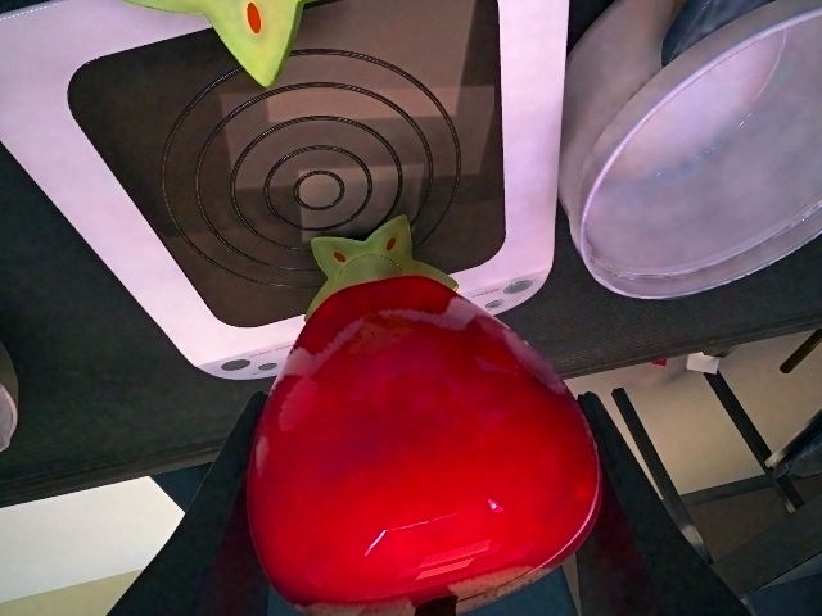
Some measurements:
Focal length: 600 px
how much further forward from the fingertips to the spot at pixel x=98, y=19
7.5 cm.
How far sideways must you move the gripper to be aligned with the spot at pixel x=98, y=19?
Left: 7.4 cm.
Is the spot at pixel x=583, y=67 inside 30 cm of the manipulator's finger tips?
Yes.
